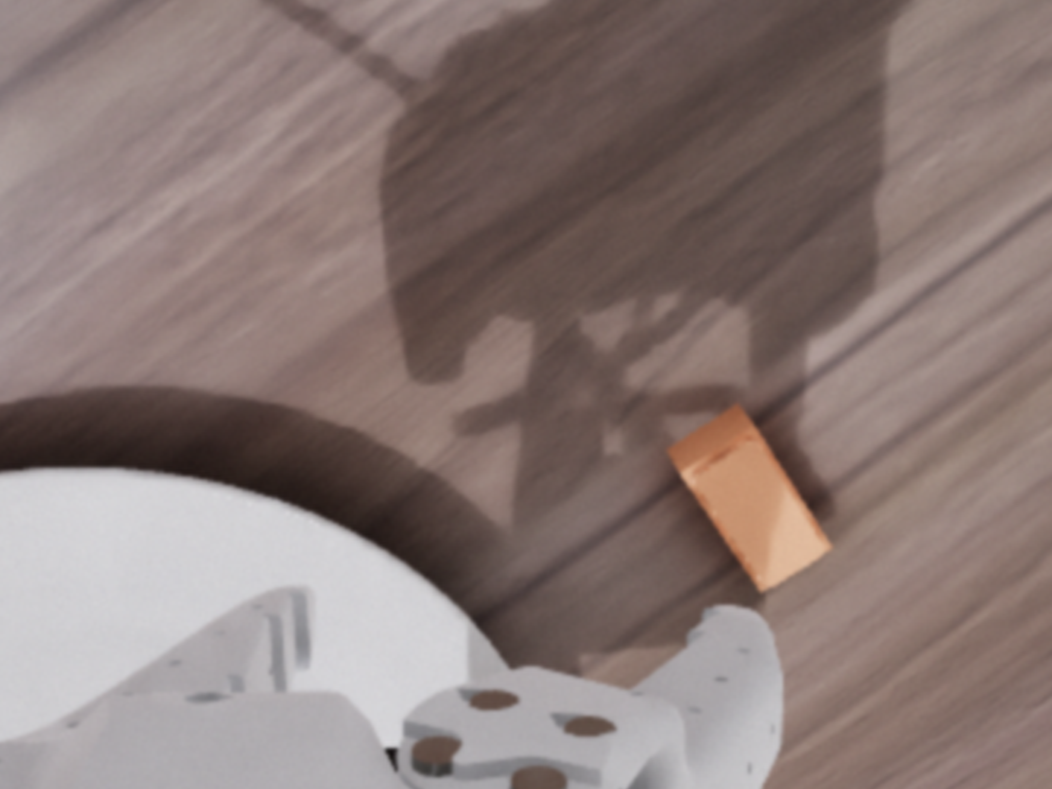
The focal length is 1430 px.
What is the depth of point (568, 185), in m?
0.243
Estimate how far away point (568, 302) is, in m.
0.252
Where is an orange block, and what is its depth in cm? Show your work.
Pixel: (767, 495)
Opposite edges: (701, 426), (797, 570)
Size in pixels = √((797 − 701)² + (570 − 426)²) = 173 px
True size ≈ 3.3 cm
Distance = focal length × true size ÷ size in pixels = 1430 × 3.3 ÷ 173 = 27.3 cm
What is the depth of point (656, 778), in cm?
13.7
